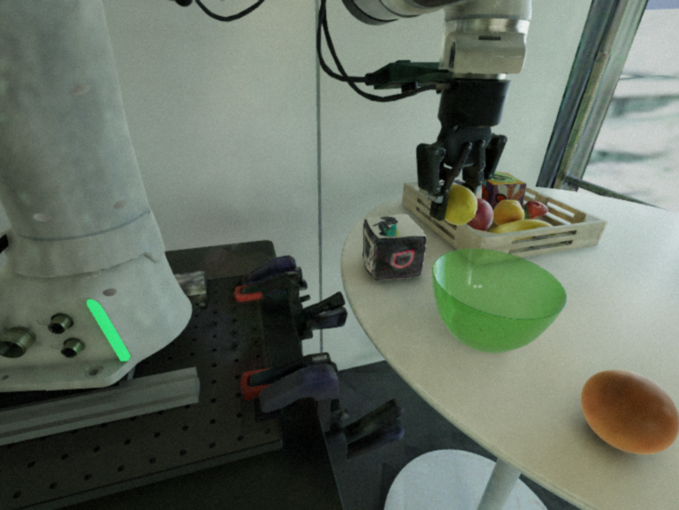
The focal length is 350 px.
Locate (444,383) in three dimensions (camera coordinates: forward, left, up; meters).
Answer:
(0.392, -0.118, -0.144)

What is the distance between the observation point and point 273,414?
0.35 metres

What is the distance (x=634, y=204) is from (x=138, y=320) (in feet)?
3.70

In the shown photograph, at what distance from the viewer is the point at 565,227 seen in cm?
63.8

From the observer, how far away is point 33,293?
1.032 ft

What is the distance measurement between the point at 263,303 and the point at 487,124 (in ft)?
1.28

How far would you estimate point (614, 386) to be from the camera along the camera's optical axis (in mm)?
314

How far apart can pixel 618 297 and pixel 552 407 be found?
0.953 ft

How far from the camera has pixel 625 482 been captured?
0.996 ft

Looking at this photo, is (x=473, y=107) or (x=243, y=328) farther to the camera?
(x=243, y=328)

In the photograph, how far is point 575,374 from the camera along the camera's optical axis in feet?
1.34

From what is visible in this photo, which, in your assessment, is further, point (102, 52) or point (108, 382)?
point (108, 382)

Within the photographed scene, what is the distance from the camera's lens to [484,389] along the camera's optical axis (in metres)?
0.39

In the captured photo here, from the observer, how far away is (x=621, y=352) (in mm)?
438

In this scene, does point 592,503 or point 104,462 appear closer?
point 592,503

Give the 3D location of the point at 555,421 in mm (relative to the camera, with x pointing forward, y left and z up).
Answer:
(353, -220, -169)

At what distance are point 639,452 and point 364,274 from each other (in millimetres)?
382

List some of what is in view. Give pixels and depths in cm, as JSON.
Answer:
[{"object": "round fruit", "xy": [623, 409], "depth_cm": 30.0}, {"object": "green bowl", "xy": [512, 302], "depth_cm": 48.1}, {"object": "printed cube", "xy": [406, 249], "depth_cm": 54.0}]
